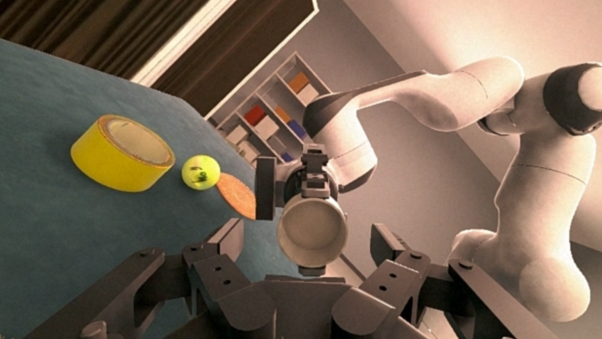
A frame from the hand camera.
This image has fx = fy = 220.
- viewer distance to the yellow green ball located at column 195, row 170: 391 millimetres
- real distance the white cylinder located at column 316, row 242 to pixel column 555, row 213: 468 millimetres
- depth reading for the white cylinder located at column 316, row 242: 192 millimetres
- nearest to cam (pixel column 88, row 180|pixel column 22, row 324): pixel column 22, row 324
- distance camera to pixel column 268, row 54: 1678 millimetres
